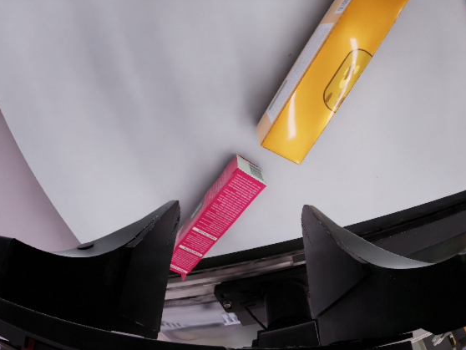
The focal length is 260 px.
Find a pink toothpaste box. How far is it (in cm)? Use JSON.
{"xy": [188, 250], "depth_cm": 28.7}
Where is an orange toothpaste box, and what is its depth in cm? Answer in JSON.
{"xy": [311, 93], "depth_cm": 18.3}
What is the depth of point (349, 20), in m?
0.150
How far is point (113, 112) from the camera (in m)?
0.221
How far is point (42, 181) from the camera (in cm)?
25.5
